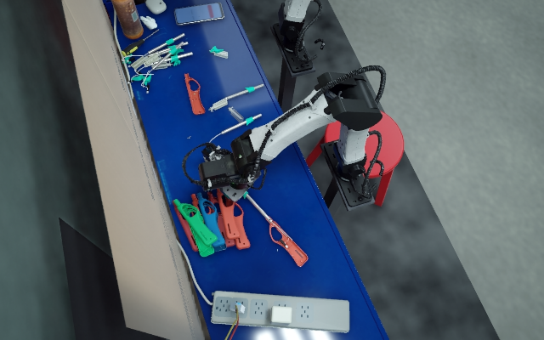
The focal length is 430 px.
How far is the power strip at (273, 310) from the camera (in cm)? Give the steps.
Actual size ≈ 32.6 cm
Endpoints: (212, 306), (349, 316)
Size in the image = √((349 − 212)² + (316 − 306)²) = 137 px
Distance = focal length × actual size / size in the image = 430 × 32.6 / 137 = 102.3 cm
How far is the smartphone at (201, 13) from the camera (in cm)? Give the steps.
Actual size ≈ 15.6 cm
Endpoints: (175, 17), (222, 10)
Size in the image = √((222 − 175)² + (17 − 10)²) = 48 px
Distance = focal length × actual size / size in the image = 430 × 15.6 / 48 = 139.8 cm
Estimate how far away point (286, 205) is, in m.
1.150
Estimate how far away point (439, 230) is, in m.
1.930
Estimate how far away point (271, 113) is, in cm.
126.7
